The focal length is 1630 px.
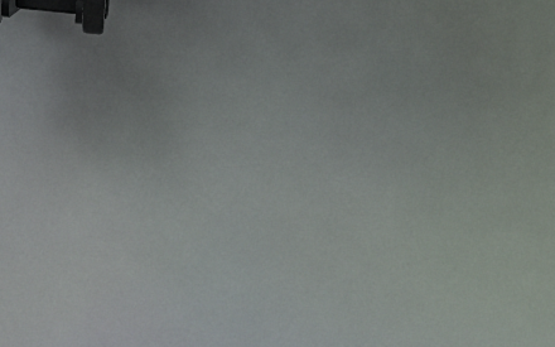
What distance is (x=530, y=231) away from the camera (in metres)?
0.40

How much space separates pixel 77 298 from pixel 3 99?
5.3 centimetres

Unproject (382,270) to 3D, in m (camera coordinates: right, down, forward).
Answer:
(0.025, 0.023, 0.393)

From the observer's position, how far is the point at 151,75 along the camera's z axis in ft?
1.33

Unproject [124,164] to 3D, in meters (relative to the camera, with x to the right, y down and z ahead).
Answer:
(-0.037, -0.002, 0.395)

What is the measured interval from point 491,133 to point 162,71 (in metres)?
0.08

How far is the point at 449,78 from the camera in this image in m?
0.41

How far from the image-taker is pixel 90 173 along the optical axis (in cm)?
39.4

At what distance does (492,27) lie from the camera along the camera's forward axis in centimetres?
41.9

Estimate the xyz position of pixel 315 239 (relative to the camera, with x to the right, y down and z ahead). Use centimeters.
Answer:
(0.9, 1.6, 39.4)

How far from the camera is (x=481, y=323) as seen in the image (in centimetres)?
39.2

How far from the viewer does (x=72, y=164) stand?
1.292 ft

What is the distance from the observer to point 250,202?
0.40 metres

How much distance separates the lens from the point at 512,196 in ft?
1.32

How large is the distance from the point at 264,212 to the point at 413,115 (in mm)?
46
